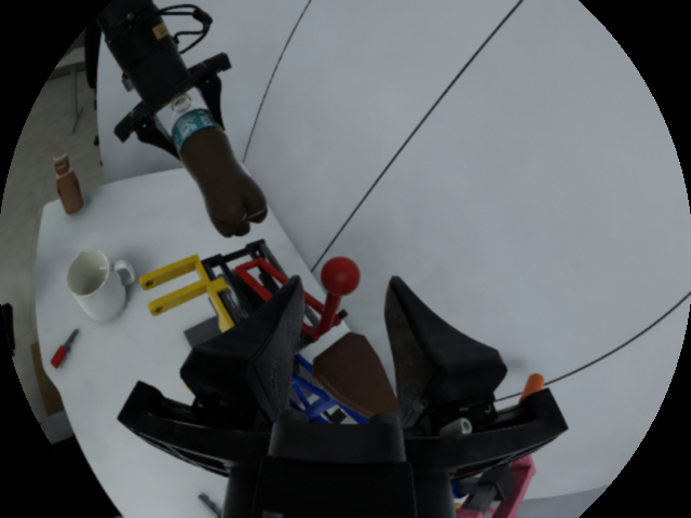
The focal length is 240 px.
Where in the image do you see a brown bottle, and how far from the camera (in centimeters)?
(80, 202), 27.6 centimeters

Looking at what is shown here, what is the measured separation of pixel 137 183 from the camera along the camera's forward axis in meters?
0.41

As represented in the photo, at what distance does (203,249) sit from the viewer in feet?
1.40

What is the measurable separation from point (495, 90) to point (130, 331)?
0.62 meters

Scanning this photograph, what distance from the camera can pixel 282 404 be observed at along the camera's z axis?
75 millimetres

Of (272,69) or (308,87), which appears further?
(272,69)

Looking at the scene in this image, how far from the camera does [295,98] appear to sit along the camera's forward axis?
1.369 ft

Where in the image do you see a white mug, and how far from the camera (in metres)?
(102, 288), 0.212 metres

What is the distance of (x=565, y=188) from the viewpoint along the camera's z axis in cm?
17.6

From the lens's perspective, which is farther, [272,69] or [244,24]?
[272,69]

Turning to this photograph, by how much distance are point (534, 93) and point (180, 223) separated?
0.63 m

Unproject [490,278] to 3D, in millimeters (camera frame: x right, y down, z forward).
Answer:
(187, 26, 269)

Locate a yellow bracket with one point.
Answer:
(172, 274)

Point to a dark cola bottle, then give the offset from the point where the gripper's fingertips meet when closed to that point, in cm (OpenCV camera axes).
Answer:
[208,157], offset (-13.9, -12.0, 8.0)

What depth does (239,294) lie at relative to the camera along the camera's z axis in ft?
0.71

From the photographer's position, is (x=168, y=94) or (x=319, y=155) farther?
(x=319, y=155)

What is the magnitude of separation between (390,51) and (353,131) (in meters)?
0.15

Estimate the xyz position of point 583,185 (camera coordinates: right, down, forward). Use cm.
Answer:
(25.6, -8.0, 15.8)

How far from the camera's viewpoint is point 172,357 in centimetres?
29.0

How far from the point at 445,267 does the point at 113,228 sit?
2.044 ft

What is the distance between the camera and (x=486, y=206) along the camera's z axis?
0.25 metres
